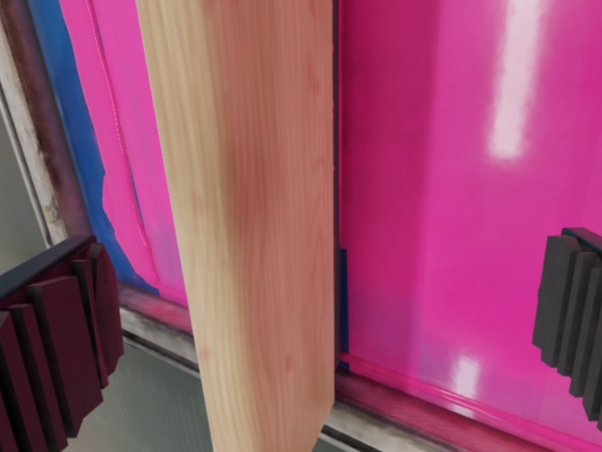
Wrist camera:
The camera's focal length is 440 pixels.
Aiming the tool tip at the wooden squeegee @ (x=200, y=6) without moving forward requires 29 millimeters to the left and 54 millimeters up.
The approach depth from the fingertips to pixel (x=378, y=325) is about 152 millimeters.
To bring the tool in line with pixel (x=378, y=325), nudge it right.
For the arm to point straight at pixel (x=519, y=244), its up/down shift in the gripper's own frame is 31 millimeters down.
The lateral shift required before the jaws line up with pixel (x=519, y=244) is 86 millimeters to the right.
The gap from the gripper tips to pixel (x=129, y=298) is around 343 millimeters.
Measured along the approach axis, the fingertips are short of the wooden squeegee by 38 millimeters.
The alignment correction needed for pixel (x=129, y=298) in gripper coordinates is 167 millimeters to the left and 136 millimeters down.
